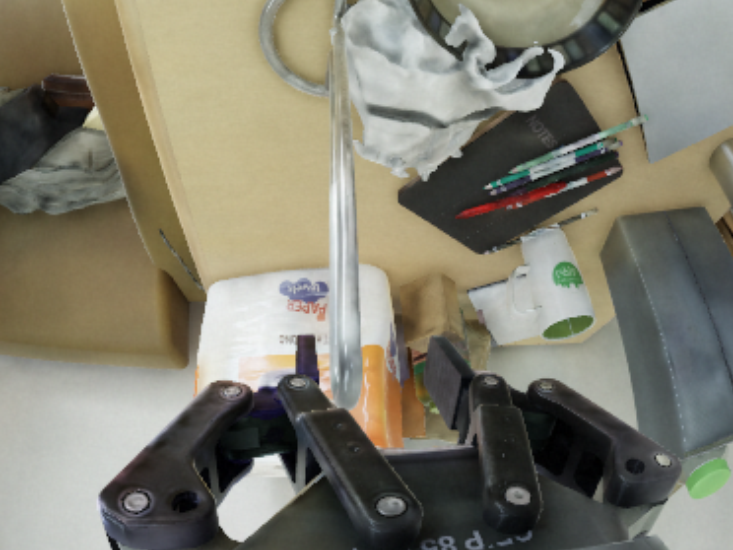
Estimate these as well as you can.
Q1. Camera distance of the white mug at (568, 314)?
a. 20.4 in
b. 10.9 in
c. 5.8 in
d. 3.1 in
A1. a. 20.4 in

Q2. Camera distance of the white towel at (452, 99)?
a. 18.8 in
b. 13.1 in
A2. b. 13.1 in

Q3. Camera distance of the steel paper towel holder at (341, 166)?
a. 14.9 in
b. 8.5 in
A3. b. 8.5 in

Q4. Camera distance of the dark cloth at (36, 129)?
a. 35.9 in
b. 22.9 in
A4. b. 22.9 in

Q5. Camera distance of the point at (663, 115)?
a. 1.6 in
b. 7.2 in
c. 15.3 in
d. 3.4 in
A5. c. 15.3 in

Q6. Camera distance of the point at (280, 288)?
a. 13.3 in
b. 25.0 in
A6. b. 25.0 in

